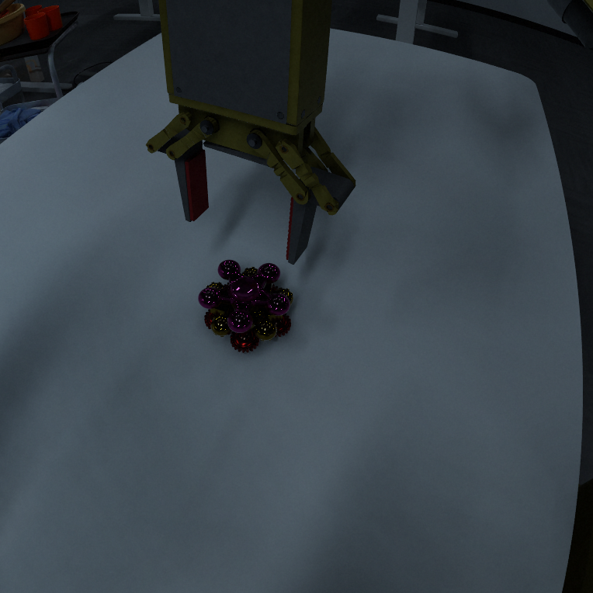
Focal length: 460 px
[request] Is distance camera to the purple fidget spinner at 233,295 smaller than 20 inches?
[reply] Yes.
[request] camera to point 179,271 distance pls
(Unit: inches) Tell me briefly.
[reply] 16.9 inches or so.
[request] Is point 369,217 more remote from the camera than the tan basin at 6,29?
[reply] No.
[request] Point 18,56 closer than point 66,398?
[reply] No.
